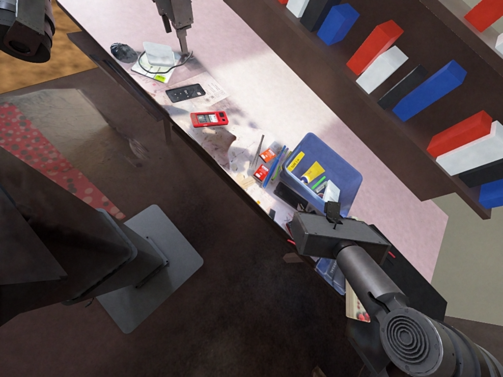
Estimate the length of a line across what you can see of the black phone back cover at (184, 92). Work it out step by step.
Real size ≈ 12.0 cm
Opposite edges: (168, 96), (203, 89)
Size in pixels = √((203 - 168)² + (96 - 89)²) = 36 px
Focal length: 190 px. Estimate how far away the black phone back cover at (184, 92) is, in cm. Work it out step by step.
Distance from the camera = focal length · real size / size in pixels = 190 · 12.0 / 36 = 63.3 cm
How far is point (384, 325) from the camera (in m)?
0.21
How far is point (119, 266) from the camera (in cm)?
44.8
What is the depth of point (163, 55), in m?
0.62
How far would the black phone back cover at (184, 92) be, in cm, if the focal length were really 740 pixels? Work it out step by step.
Distance from the camera = focal length · real size / size in pixels = 740 · 12.0 / 36 = 246.7 cm
